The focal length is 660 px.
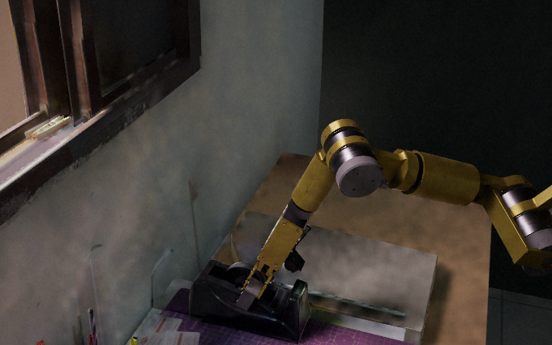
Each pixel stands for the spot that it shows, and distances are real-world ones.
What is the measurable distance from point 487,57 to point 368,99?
0.406 m

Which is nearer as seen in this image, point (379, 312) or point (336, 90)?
point (379, 312)

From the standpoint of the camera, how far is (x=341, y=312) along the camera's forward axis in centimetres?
123.9

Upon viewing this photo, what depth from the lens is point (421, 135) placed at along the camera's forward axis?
2248 mm

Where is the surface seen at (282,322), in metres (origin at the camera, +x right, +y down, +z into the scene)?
(0.011, 0.254, 1.108)

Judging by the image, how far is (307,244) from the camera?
141.5 cm

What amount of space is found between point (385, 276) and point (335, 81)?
1064 millimetres

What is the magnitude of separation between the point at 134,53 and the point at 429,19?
49.71 inches

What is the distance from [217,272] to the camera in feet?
3.827

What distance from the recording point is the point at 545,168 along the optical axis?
2.172m

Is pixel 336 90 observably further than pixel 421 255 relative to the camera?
Yes

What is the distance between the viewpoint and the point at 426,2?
6.706ft

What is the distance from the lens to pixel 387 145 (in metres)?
2.303

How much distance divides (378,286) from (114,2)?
728mm

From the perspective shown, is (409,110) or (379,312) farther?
(409,110)

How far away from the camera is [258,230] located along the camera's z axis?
4.793 feet

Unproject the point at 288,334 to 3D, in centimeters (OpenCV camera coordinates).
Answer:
(2.2, 27.4, 110.6)
